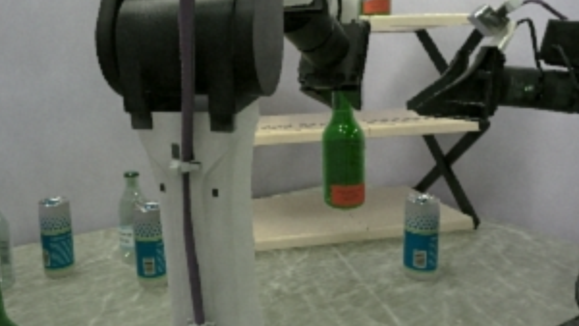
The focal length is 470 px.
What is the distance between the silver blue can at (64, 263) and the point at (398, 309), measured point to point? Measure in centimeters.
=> Close to 54.5 centimetres.
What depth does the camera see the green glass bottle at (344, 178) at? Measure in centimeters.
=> I'd say 68.1 centimetres.
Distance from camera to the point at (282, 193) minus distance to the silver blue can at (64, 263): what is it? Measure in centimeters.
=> Roughly 52.0 centimetres.
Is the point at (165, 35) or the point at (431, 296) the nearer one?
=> That's the point at (165, 35).
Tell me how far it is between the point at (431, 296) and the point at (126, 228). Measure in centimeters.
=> About 51.2 centimetres apart.
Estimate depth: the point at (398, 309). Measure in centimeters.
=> Looks like 73.2 centimetres.
